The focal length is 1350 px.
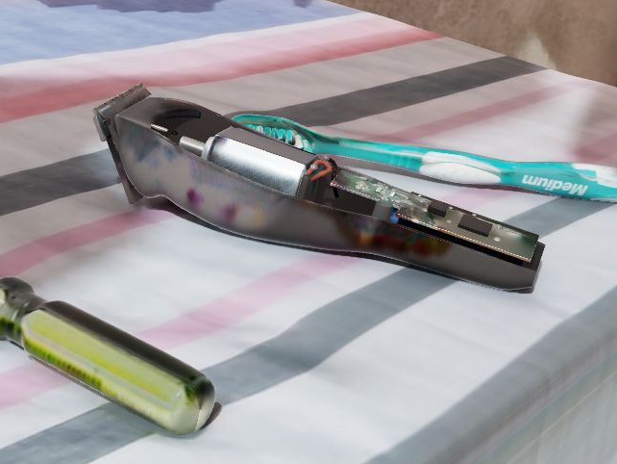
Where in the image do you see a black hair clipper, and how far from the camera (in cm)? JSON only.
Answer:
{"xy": [146, 151], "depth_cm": 42.5}

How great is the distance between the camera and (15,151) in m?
0.477

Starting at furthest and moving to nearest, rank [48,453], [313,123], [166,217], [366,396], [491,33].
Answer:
[491,33], [313,123], [166,217], [366,396], [48,453]

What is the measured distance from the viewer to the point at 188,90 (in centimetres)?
57.4

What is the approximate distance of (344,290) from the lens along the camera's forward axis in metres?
0.400

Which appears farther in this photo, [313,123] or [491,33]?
[491,33]

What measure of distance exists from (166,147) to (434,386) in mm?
124

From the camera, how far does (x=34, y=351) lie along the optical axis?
1.065ft

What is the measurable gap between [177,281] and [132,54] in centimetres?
25.1

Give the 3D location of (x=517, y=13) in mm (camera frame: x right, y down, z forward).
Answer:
(182, -190, 1166)

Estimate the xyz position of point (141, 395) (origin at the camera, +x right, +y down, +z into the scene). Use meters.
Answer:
(-0.037, 0.036, 0.306)

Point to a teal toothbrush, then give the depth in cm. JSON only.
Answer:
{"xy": [577, 183], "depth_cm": 50.5}

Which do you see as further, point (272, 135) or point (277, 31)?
point (277, 31)

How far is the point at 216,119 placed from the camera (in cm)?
45.6

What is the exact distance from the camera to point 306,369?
349mm

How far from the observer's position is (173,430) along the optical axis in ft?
0.996

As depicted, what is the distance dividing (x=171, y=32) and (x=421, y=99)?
13.4 cm

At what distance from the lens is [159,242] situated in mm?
417

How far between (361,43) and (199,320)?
36.3cm
